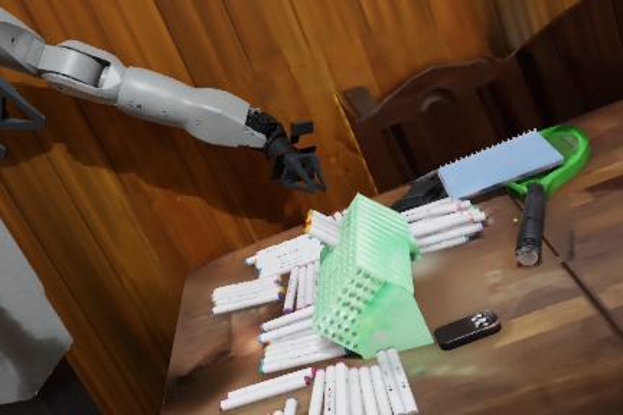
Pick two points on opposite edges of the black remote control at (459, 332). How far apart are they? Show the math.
Actual span ≈ 9.2 cm
Edges: (437, 341), (498, 318)
Apparent span = sqrt((498 - 437)^2 + (341 - 318)^2) = 65 px
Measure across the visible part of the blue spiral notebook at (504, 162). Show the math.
Actual span ≈ 21.0 cm
Edges: (444, 185), (550, 145)
Apparent span = sqrt((550 - 444)^2 + (185 - 145)^2) = 113 px
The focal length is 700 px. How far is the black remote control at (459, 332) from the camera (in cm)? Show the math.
Depth = focal length * actual span / apparent span = 700 * 9.2 / 65 = 99.1 cm
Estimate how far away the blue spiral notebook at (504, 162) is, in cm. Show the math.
Depth = focal length * actual span / apparent span = 700 * 21.0 / 113 = 130.1 cm
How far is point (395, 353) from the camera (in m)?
1.019
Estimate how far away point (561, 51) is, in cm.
155.5
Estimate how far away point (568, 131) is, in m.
1.391
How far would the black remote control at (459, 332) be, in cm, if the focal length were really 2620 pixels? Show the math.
Depth = focal length * actual span / apparent span = 2620 * 9.2 / 65 = 370.8 cm
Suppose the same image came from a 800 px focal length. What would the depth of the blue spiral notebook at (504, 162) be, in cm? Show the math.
Depth = focal length * actual span / apparent span = 800 * 21.0 / 113 = 148.7 cm
